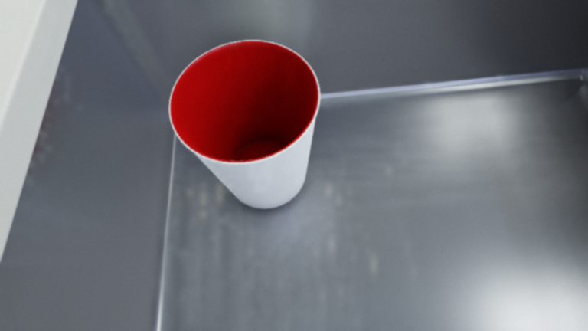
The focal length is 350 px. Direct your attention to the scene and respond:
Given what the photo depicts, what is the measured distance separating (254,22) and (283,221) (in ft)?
0.51

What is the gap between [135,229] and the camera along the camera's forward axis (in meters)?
0.24

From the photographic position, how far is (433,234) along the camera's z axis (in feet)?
0.89

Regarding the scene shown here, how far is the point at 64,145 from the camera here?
17.8cm

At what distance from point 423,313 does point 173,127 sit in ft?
0.70

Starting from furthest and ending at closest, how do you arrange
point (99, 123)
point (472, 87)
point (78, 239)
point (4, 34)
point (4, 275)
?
point (472, 87) → point (99, 123) → point (78, 239) → point (4, 34) → point (4, 275)

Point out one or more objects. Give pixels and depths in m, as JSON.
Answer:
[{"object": "cup", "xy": [229, 87], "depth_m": 0.255}]

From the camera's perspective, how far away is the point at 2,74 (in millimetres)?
149

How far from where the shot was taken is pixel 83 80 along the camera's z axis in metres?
0.20

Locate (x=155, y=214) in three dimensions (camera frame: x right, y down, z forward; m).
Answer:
(-0.110, 0.039, 0.277)

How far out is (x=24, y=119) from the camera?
0.493ft

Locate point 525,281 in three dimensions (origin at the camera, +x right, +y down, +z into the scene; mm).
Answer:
(169, 85, 253)

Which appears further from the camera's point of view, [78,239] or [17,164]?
[78,239]

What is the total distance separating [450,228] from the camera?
0.27 meters

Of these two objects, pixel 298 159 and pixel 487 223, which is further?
pixel 487 223

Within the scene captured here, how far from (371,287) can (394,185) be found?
0.281 ft

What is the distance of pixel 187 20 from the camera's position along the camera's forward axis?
246mm

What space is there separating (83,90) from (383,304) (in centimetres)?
24.1
